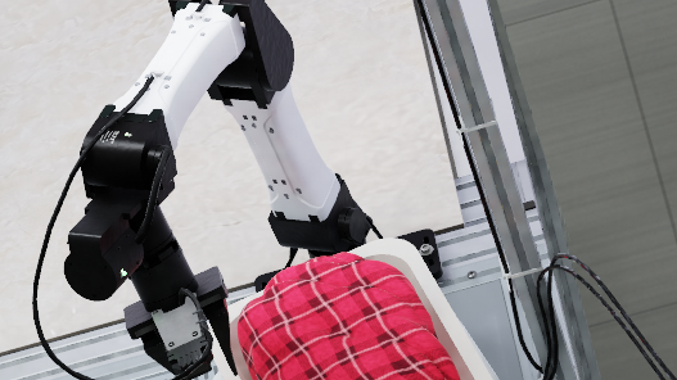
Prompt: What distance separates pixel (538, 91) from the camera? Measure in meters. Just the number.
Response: 6.17

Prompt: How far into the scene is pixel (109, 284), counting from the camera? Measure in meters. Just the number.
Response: 4.36

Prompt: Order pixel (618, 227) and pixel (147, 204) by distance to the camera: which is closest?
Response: pixel (147, 204)

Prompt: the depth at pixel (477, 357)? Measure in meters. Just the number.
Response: 4.53

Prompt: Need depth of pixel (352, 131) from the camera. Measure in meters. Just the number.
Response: 5.07

